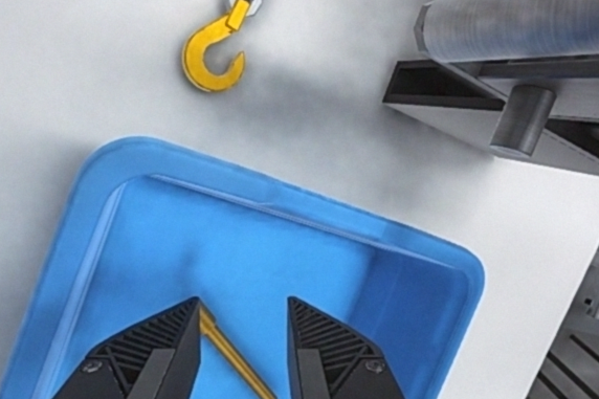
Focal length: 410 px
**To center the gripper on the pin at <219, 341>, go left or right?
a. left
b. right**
a

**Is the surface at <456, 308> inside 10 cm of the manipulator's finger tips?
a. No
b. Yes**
a

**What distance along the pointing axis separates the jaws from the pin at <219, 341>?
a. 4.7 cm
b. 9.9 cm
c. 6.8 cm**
b

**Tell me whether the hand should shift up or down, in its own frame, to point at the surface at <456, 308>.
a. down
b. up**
a

